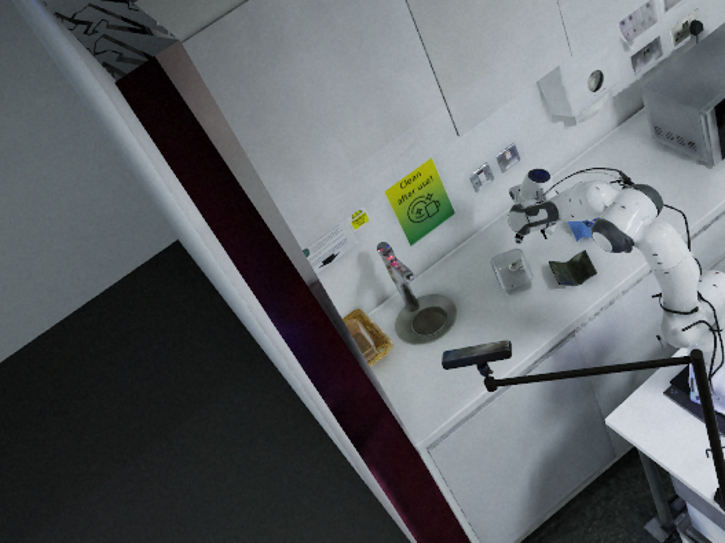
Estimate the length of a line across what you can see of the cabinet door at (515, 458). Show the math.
Physical span ≈ 59.7 cm
Edges: (458, 505), (595, 396)
Span in the image = √((595 - 458)² + (505 - 396)²) = 175 px
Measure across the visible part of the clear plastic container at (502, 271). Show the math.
Physical span ≈ 11.8 cm
Edges: (496, 278), (529, 266)
Span in the image = √((529 - 496)² + (278 - 266)²) = 35 px
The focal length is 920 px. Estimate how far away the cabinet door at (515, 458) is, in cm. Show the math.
Depth = focal length · physical span / span in the image = 920 · 59.7 / 175 = 313.9 cm
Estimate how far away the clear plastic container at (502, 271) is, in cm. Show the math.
Depth = focal length · physical span / span in the image = 920 · 11.8 / 35 = 310.2 cm
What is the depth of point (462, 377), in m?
2.906
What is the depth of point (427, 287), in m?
3.250
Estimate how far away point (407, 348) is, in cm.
307.9
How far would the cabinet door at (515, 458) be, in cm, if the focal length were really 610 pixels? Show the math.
Depth = focal length · physical span / span in the image = 610 · 59.7 / 175 = 208.1 cm
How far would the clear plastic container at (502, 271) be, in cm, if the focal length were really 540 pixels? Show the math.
Depth = focal length · physical span / span in the image = 540 · 11.8 / 35 = 182.1 cm
